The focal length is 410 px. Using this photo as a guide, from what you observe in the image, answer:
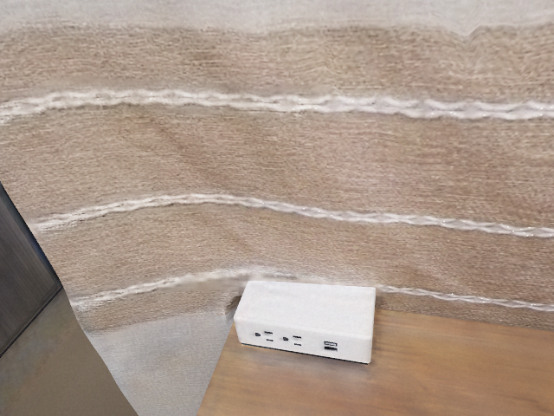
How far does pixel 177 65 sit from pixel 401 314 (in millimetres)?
345

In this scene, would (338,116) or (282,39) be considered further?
(338,116)

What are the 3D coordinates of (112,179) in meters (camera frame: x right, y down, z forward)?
(-0.151, -0.026, 0.373)

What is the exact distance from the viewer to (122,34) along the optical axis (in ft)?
0.944

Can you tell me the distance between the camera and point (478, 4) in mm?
230

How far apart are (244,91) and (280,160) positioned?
6.6 cm

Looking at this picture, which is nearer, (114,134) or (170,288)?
(114,134)

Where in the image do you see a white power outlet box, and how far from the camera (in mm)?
(284,321), 406 mm

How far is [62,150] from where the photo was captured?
35.1cm

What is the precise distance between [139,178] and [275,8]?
7.86 inches

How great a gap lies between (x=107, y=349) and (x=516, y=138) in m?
0.500

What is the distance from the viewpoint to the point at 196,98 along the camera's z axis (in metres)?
0.314

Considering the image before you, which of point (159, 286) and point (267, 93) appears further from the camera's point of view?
point (159, 286)

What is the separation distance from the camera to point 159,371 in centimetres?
54.5

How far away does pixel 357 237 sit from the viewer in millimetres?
377

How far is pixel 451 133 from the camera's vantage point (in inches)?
11.13

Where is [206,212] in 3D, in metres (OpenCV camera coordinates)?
(-0.070, 0.005, 0.402)

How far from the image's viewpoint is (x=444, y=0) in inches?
9.14
